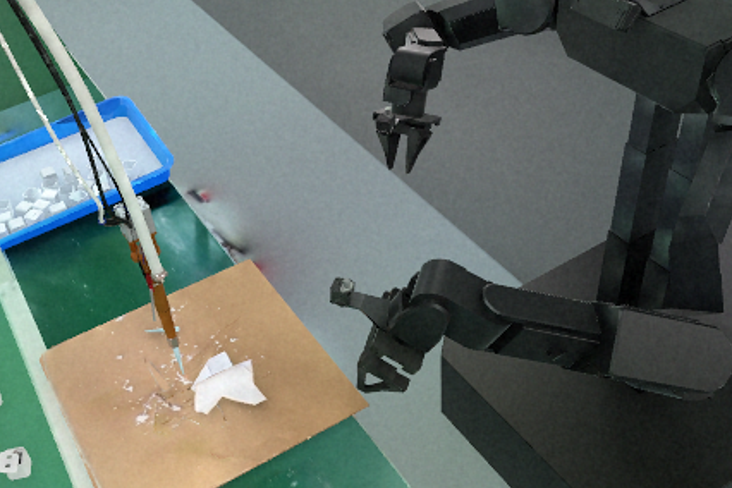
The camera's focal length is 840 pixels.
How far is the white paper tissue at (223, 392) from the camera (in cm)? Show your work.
True size ≈ 9.5 cm
Edges: (194, 404), (254, 381)
Apparent size = √((254 - 194)² + (404 - 381)²) = 64 px
Distance from the camera = focal length × true size / apparent size = 840 × 9.5 / 64 = 124.7 cm
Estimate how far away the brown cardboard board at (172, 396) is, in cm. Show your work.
True size ≈ 38.9 cm
Edges: (77, 448), (304, 326)
Apparent size = √((304 - 77)² + (448 - 326)²) = 258 px
Distance from the camera = focal length × true size / apparent size = 840 × 38.9 / 258 = 126.7 cm
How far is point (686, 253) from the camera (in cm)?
105.8
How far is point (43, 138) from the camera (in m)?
1.828
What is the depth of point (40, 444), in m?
1.246
